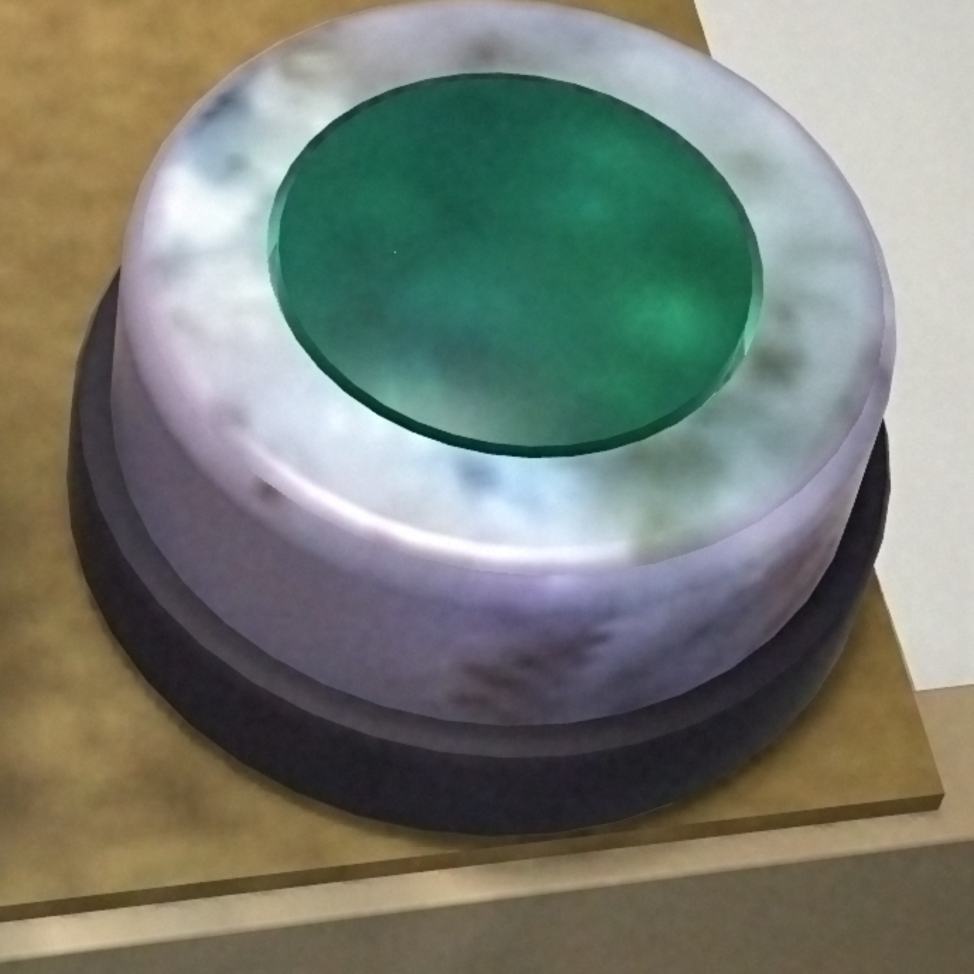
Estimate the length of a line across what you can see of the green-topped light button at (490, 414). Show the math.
Real span ~ 7.5 cm
Edge pixels: (357, 815), (622, 19)
Span in the image = sqrt((622 - 357)**2 + (815 - 19)**2) = 839 px
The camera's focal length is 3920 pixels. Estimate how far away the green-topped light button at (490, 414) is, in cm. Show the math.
Depth = focal length * real span / span in the image = 3920 * 7.5 / 839 = 35.0 cm
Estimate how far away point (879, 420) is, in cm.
32.8
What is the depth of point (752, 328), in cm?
33.4
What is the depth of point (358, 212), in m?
0.331
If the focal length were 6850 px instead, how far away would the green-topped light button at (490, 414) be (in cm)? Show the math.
Depth = focal length * real span / span in the image = 6850 * 7.5 / 839 = 61.2 cm
